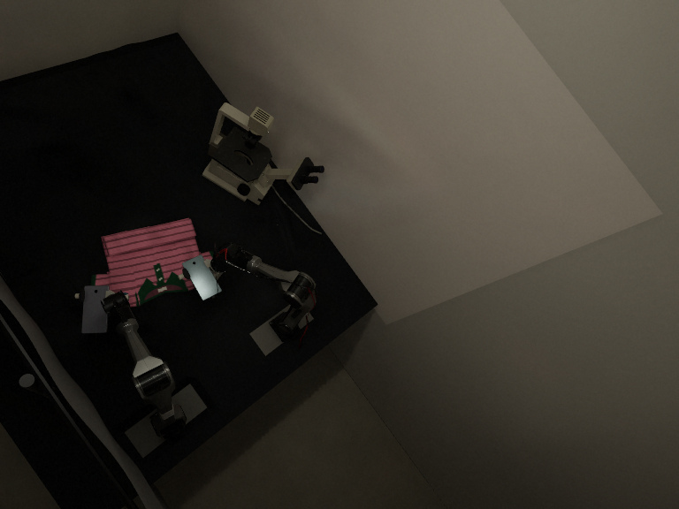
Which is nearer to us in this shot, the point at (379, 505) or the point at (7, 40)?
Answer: point at (7, 40)
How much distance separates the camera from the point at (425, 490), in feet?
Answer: 9
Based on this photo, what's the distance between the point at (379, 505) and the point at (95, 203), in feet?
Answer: 7
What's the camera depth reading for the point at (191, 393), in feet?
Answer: 5
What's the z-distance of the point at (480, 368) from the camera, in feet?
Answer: 6
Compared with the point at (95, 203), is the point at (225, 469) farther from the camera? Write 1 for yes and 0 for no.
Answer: 1
